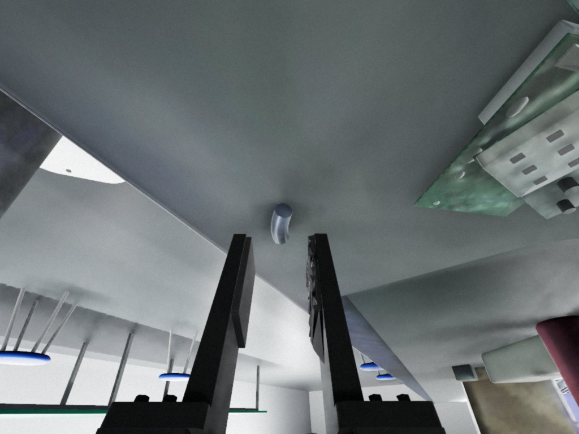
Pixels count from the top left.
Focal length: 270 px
Checking the bent metal rod seen at column 281, row 211 against the spot at column 483, row 291, the farther from the camera turns out to be the spot at column 483, row 291.
Checking the spot at column 181, row 241 against the spot at column 115, row 86, the farther from the camera turns out to be the spot at column 181, row 241.
Checking the spot at column 51, row 89 against the spot at column 238, row 192, the farther from the camera turns out to be the spot at column 238, row 192.
Along the camera's viewing axis, the spot at column 133, row 208 is 1.294 metres out.
The bent metal rod seen at column 281, row 211 and the spot at column 51, row 89 sit about 0.100 metres from each other.
From the lens, the spot at column 14, row 209 is about 1.269 metres away.
The distance of the spot at column 483, row 291 from the spot at column 238, row 192 is about 0.272 metres.
